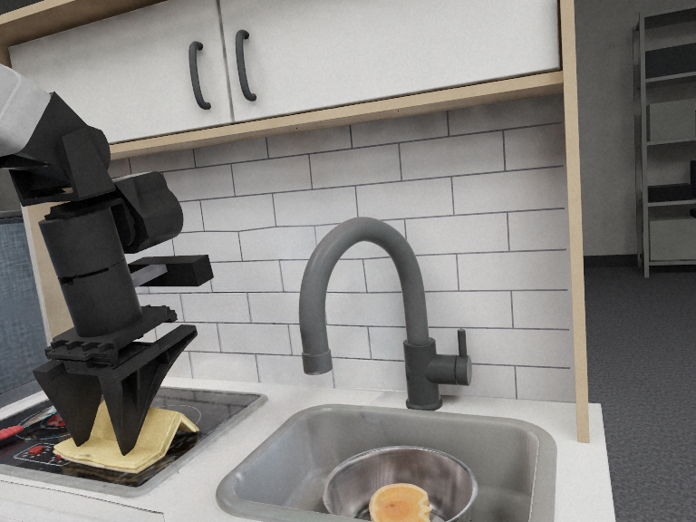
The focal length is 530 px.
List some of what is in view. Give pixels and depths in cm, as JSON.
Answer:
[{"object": "tap lever", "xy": [460, 374], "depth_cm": 48.9}, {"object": "tap spout", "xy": [409, 277], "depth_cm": 49.4}, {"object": "spoon", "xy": [4, 434], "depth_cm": 51.8}]

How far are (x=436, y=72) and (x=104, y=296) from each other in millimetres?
335

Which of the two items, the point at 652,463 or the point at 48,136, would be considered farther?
the point at 652,463

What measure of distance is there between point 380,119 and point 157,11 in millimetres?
248

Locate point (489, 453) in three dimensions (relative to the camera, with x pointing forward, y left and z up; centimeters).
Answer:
(46.7, -12.6, -17.1)

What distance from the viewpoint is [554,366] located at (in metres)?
0.496

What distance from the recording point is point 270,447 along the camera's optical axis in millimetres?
461

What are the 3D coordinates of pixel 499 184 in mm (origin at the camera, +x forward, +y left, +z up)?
(487, -140, 71)

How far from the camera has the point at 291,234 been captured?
1.904 ft

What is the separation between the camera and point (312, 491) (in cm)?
50.1

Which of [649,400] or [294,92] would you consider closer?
[294,92]

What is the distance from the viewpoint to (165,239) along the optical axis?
0.522 m

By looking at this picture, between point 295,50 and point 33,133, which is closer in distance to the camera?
point 33,133

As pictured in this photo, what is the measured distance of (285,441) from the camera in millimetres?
484

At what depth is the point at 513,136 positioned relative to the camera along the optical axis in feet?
1.559

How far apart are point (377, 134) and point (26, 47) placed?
41.9 cm

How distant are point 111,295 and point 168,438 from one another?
13.7 cm

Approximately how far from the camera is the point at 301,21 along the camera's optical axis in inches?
18.42
